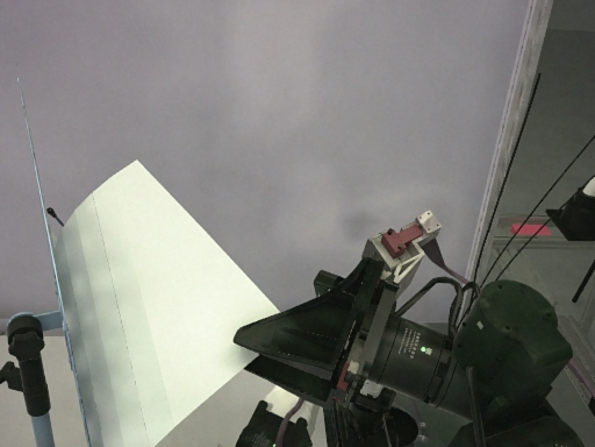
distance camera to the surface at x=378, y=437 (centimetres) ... 121
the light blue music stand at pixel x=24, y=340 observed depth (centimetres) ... 65
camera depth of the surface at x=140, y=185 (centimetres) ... 60
